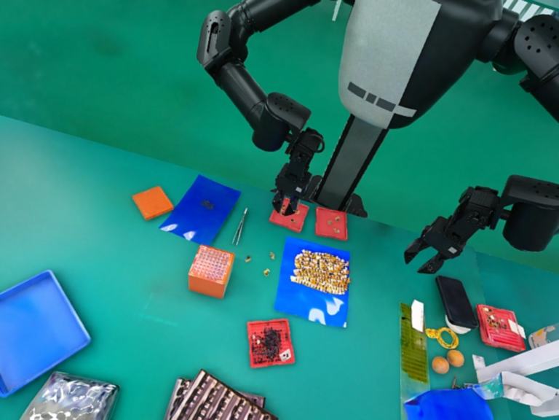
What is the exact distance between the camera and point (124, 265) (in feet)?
2.658

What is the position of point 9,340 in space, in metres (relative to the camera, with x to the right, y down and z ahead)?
(-0.547, 0.264, 0.666)

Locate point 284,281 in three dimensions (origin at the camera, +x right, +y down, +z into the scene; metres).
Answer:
(0.014, 0.189, 0.869)

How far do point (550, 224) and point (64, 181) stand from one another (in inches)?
44.55

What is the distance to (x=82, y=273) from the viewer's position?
2.554 feet

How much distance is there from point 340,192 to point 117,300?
38.08 inches

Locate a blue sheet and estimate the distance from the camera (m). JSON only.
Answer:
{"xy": [315, 300], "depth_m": 0.855}

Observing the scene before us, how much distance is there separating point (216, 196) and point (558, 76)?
2.794 feet

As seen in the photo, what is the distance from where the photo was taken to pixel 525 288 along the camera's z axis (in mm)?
1014

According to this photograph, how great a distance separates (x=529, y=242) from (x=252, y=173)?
1648 mm

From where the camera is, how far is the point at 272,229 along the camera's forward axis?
96.4cm

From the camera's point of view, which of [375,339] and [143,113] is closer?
[375,339]

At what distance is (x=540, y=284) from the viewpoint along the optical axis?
103.4cm

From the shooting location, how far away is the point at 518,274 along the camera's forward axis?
3.417 ft

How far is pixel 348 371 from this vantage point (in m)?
0.766

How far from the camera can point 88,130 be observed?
203.8cm

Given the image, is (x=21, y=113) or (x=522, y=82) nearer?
(x=522, y=82)

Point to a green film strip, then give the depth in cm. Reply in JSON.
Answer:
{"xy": [418, 365], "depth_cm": 80.6}

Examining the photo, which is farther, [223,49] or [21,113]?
[21,113]

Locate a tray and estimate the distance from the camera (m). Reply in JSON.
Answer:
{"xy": [507, 340], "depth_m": 0.865}
